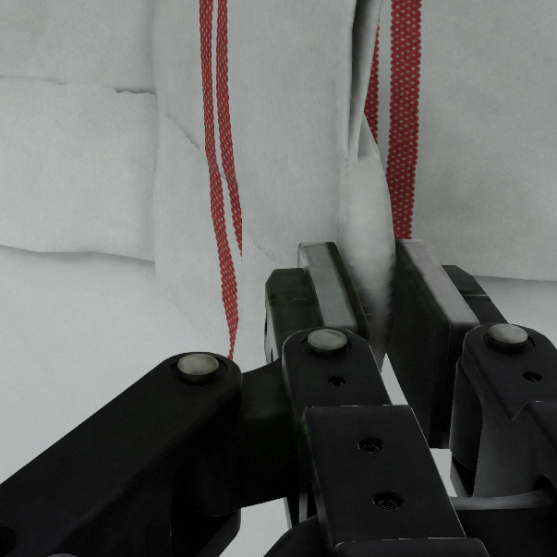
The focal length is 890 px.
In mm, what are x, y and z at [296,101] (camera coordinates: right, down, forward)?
(4, -36, 179)

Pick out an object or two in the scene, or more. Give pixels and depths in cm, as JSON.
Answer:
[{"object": "white towel", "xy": [491, 71], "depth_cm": 30.0}]

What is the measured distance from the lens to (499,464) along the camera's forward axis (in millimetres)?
115

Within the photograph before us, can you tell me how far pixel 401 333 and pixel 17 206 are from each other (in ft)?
0.77

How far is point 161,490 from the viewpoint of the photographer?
0.346 feet

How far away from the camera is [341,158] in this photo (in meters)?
0.16

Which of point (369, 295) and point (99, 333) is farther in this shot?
point (99, 333)

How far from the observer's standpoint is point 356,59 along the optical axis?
15.7cm

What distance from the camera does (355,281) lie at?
155 mm

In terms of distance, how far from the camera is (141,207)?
0.33 metres

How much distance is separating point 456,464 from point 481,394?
1.8 centimetres

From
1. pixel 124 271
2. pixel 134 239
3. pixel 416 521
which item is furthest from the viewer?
pixel 124 271

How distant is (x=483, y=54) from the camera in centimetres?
29.8

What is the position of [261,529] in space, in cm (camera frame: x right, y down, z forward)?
(-0.8, 11.3, 40.9)

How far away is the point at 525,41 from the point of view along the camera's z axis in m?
0.29

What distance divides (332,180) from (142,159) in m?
0.16

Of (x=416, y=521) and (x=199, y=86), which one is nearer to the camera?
(x=416, y=521)

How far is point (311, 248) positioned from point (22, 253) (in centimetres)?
24.6
